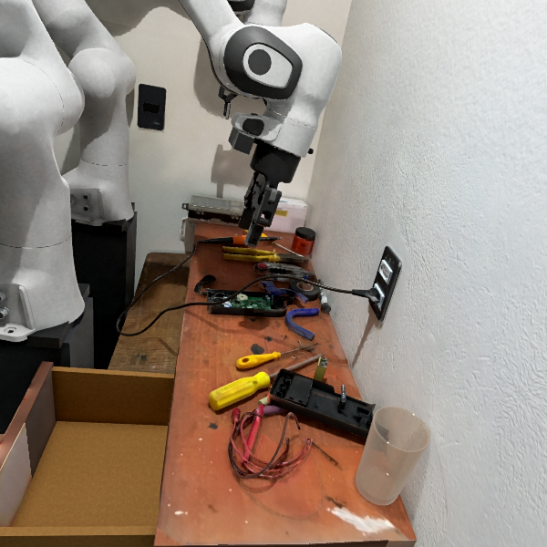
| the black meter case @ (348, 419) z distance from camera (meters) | 0.65 |
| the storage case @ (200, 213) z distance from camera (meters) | 1.23 |
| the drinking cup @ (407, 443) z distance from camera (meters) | 0.55 |
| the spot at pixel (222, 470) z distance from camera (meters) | 0.56 |
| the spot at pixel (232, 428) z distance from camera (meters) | 0.62 |
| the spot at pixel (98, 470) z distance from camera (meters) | 0.67 |
